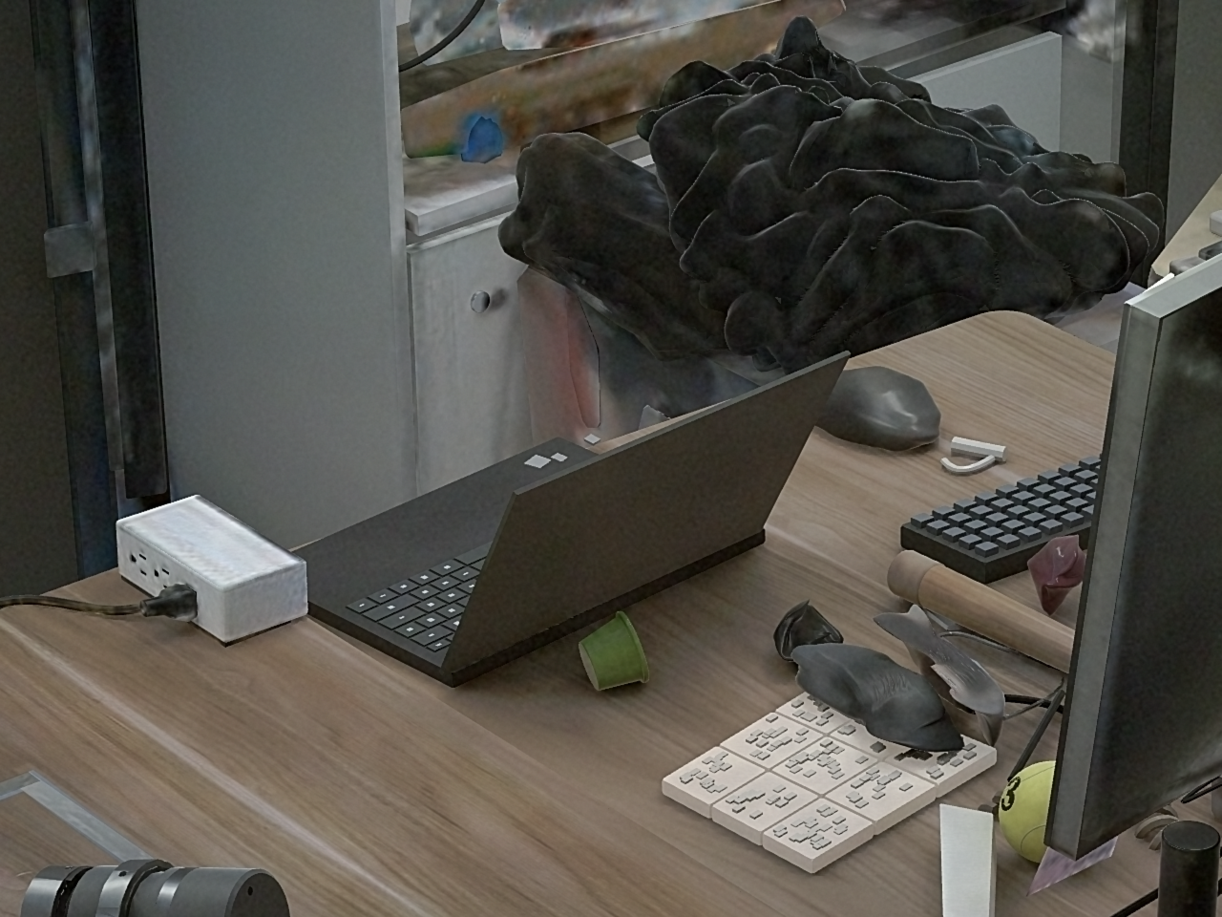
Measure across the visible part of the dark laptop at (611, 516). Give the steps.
True span ≈ 36.6 cm
Endpoints: (343, 632), (812, 430)
Span in the image = √((812 - 343)² + (632 - 430)²) = 511 px
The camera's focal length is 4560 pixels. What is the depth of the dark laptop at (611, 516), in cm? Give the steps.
Depth = focal length · true span / span in the image = 4560 · 36.6 / 511 = 326.6 cm
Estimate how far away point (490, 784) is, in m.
2.991
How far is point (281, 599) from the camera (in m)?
3.181
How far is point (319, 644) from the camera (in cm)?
316.9
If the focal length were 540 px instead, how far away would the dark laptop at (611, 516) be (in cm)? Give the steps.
Depth = focal length · true span / span in the image = 540 · 36.6 / 511 = 38.7 cm
